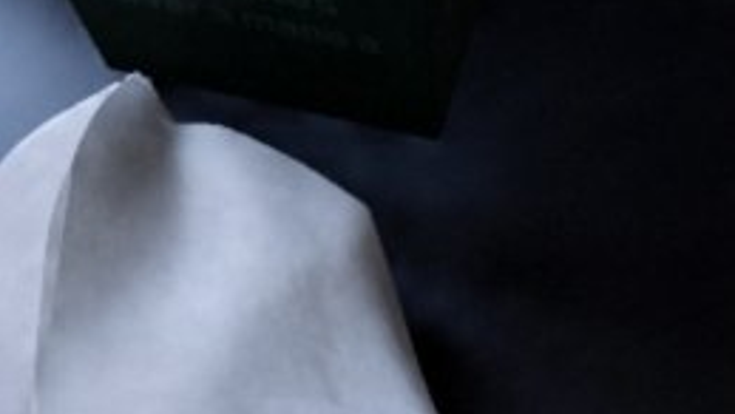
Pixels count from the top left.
Could you estimate how far the point at (387, 284) is from the camera (centimetres)? Roughly is fine. Number only. Answer: 11
Guess how far the point at (18, 284) is from the lens. I need it in centimetres. Roughly is fine. Number only. Answer: 10
How far is the point at (256, 146) from me, looking through this camera (centimetres)? Roughly is fine. Number only. Answer: 12
Depth of the point at (489, 282) minus depth of the point at (95, 163) (centimetres)? Roughly is fine. Number only. Answer: 4
Which sits further from the lens, the point at (35, 60) or the point at (324, 185)? Answer: point at (35, 60)
Q: distance between the point at (18, 284) and the point at (489, 282) (centimetres)? Roughly is fine. Number only. Answer: 6
